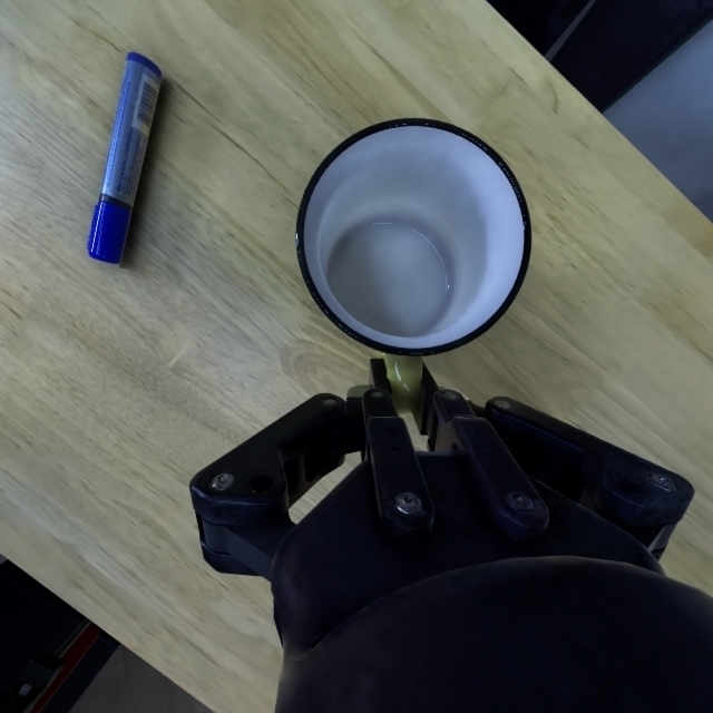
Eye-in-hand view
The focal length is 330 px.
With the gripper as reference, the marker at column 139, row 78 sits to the left.
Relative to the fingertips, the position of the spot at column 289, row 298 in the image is higher.
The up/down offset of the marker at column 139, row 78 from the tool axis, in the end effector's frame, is 15.6 centimetres up.
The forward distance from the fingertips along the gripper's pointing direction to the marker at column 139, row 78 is 9.6 centimetres.
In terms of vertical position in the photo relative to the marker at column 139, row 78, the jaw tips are further down.
